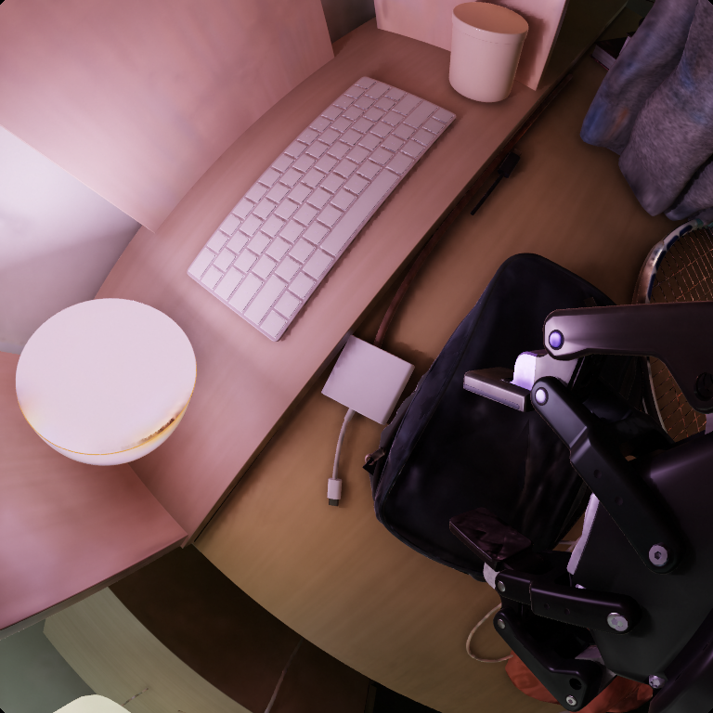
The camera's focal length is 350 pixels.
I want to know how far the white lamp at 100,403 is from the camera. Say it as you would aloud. nineteen centimetres
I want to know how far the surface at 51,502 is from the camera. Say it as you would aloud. sixteen centimetres
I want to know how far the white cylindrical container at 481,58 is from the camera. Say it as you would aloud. twenty-two centimetres
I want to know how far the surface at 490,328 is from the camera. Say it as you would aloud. twenty-three centimetres
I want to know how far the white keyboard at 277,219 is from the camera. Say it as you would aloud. twenty-seven centimetres
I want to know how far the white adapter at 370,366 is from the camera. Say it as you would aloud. twenty-six centimetres
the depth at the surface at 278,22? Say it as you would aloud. twenty-two centimetres
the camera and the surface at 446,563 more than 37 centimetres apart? no
